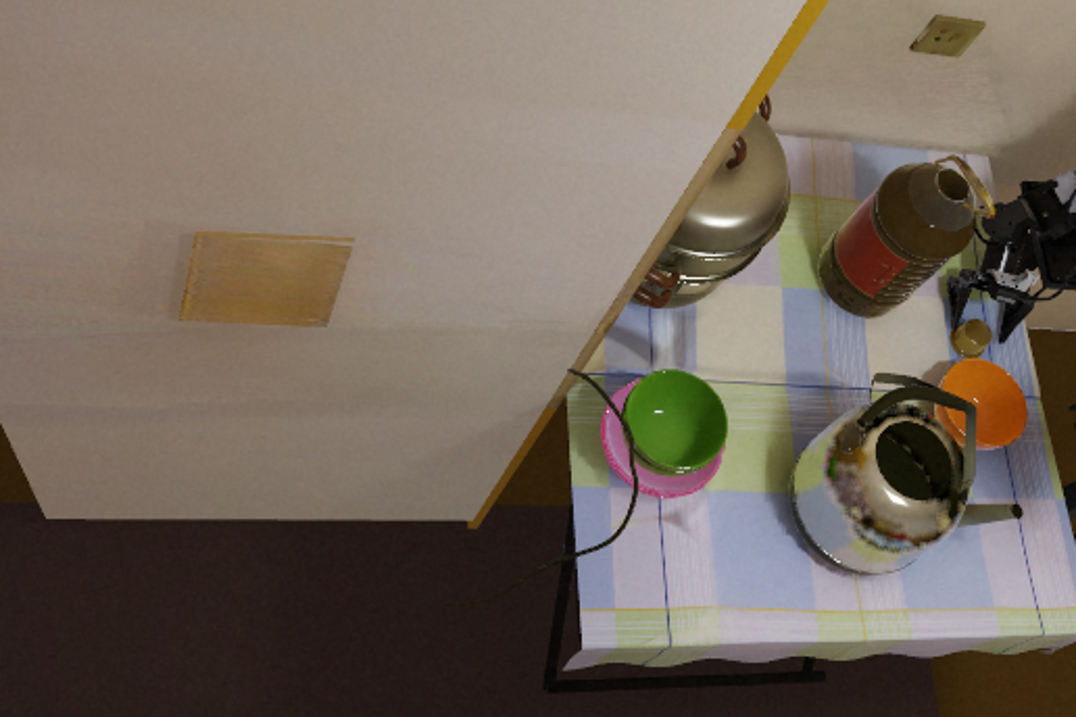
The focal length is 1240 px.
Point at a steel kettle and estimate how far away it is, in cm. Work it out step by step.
Pixel: (903, 476)
Endpoints: (792, 513), (975, 434)
Size in the image = √((975 − 792)² + (513 − 434)²) = 199 px
Actual size ≈ 28.3 cm
Depth = focal length × actual size ÷ size in the image = 1240 × 28.3 ÷ 199 = 176.3 cm
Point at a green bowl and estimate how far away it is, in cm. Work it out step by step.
Pixel: (670, 424)
Endpoints: (659, 371), (694, 468)
Size in the image = √((694 − 659)² + (468 − 371)²) = 103 px
Actual size ≈ 15.0 cm
Depth = focal length × actual size ÷ size in the image = 1240 × 15.0 ÷ 103 = 180.6 cm
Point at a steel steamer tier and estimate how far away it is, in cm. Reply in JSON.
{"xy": [670, 263], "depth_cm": 175.3}
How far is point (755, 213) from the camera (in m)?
1.71
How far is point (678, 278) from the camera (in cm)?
171.2
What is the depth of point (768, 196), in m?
1.73
